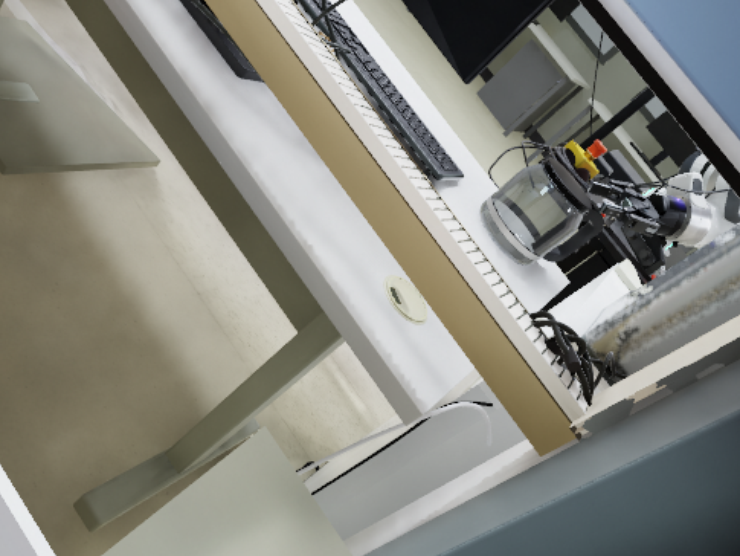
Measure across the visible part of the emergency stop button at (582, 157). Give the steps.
Actual size: about 9.2 cm
Opposite edges: (573, 167), (599, 141)
Size in the image = sqrt((599 - 573)^2 + (167 - 141)^2) = 37 px
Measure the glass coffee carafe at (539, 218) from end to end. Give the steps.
Actual size: about 18.2 cm
Opposite edges: (502, 251), (579, 184)
Size in the image = sqrt((579 - 502)^2 + (251 - 184)^2) = 102 px
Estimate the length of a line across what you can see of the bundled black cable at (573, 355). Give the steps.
Actual size: about 8.0 cm
Opposite edges: (545, 311), (593, 386)
Size in the image = sqrt((593 - 545)^2 + (386 - 311)^2) = 89 px
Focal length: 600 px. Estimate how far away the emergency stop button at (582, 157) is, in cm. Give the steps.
Distance = focal length * actual size / size in the image = 600 * 9.2 / 37 = 149.2 cm
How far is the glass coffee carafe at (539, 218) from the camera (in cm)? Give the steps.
Distance = focal length * actual size / size in the image = 600 * 18.2 / 102 = 107.1 cm
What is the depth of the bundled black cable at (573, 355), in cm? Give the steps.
Distance = focal length * actual size / size in the image = 600 * 8.0 / 89 = 53.9 cm
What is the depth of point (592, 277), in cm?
156.9
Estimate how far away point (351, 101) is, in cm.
56.3
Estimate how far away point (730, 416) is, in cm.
36.7
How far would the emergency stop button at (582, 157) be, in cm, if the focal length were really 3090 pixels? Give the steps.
Distance = focal length * actual size / size in the image = 3090 * 9.2 / 37 = 768.3 cm
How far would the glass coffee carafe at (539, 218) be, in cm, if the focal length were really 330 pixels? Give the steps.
Distance = focal length * actual size / size in the image = 330 * 18.2 / 102 = 58.9 cm
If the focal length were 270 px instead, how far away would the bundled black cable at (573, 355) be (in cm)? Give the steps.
Distance = focal length * actual size / size in the image = 270 * 8.0 / 89 = 24.3 cm
